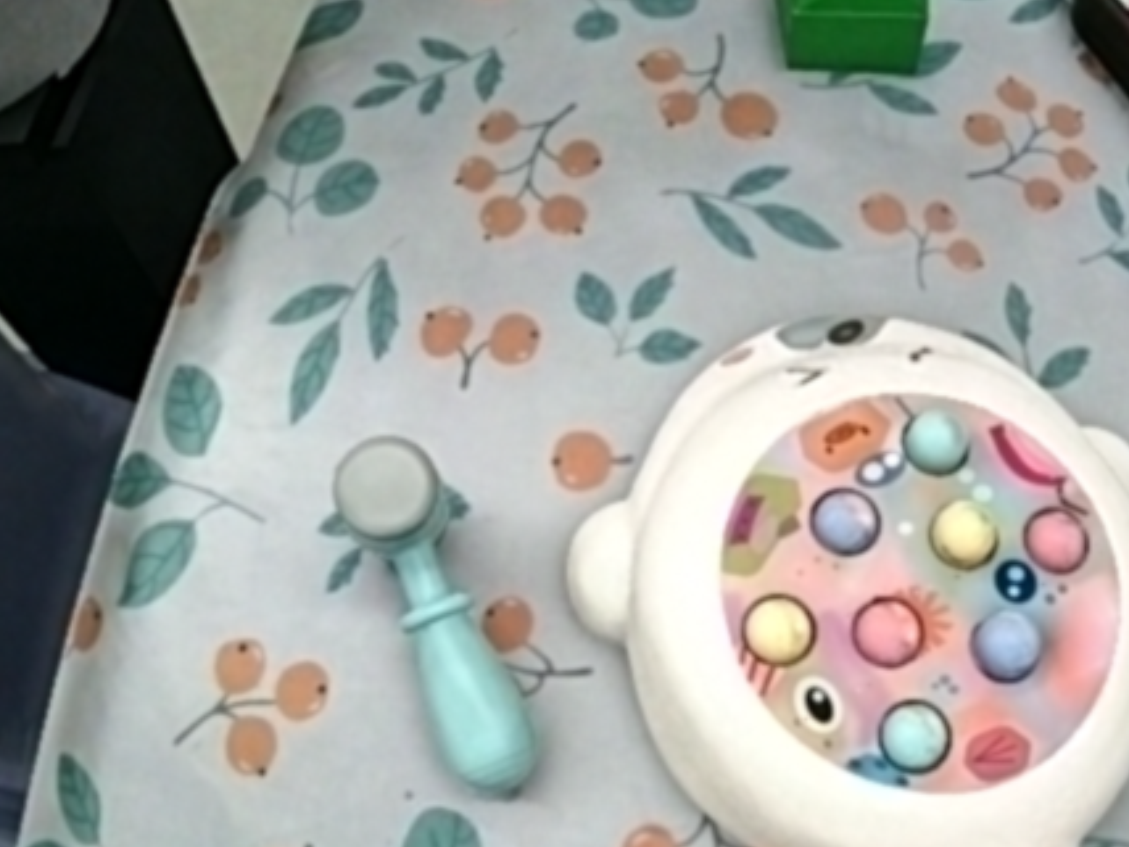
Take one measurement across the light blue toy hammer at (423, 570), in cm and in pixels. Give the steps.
Actual size ≈ 12.8 cm
Edges: (366, 440), (516, 783)
Size in the image = √((516 - 366)² + (783 - 440)²) = 374 px
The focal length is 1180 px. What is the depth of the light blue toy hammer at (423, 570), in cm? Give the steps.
Distance = focal length · actual size / size in the image = 1180 · 12.8 / 374 = 40.4 cm
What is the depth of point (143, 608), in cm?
44.5
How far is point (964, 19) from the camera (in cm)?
54.4
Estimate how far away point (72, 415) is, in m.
0.621
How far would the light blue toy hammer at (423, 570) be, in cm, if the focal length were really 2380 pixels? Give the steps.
Distance = focal length · actual size / size in the image = 2380 · 12.8 / 374 = 81.5 cm
